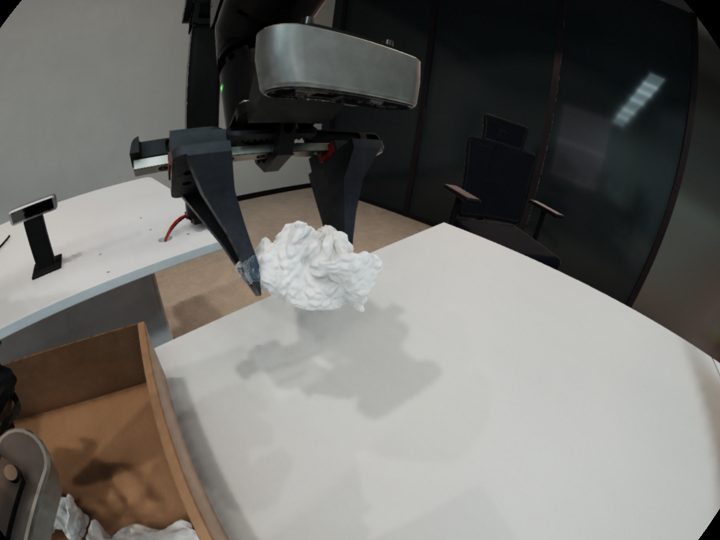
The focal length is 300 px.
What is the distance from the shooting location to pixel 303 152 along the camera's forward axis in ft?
0.592

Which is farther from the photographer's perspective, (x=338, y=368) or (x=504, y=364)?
(x=504, y=364)

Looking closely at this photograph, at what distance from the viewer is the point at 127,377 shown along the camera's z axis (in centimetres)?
17.5

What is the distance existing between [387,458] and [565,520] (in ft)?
0.486

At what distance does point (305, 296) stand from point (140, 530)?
17.1 cm

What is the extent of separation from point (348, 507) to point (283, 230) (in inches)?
6.71

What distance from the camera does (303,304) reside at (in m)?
0.161

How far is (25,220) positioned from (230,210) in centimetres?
44.2

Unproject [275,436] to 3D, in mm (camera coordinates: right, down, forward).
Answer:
(-59, 116, 181)

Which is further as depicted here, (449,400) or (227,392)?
(449,400)

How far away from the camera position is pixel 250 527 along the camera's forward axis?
0.392 ft

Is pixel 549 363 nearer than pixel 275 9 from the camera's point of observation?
No

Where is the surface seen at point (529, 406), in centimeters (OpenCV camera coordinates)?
(15.5, 12.2, 22.2)

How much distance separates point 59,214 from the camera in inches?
19.58

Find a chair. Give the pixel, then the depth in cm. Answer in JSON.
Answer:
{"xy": [492, 188], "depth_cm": 152.6}

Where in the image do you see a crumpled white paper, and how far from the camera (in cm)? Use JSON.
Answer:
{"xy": [344, 275], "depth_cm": 15.3}

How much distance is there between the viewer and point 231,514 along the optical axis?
0.124 m

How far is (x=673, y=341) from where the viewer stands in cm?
31.9

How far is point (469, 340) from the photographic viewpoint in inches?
11.76
